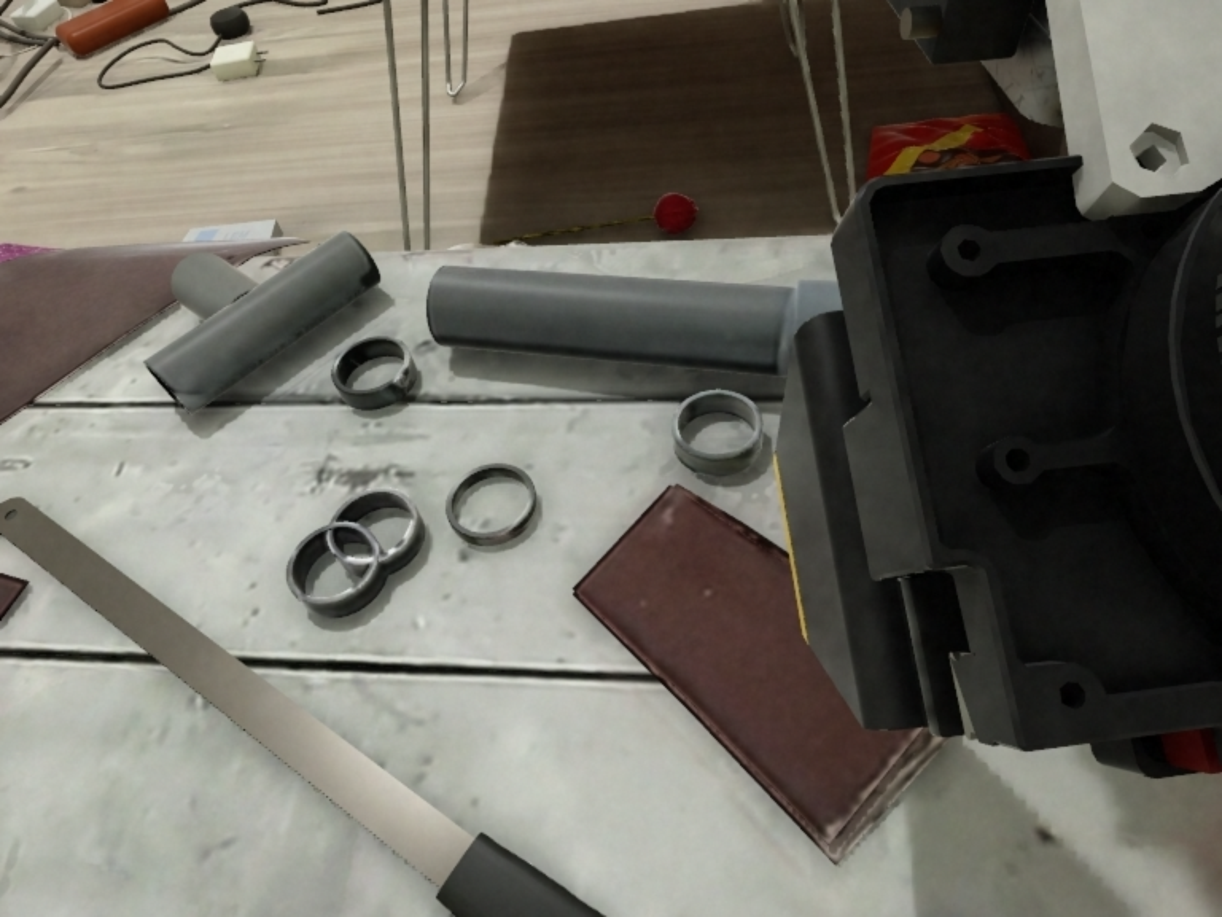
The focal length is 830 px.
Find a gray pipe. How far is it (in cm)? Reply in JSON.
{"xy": [718, 314], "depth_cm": 26.6}
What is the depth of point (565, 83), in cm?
104.3
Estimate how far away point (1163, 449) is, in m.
0.08
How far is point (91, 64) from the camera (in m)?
1.25
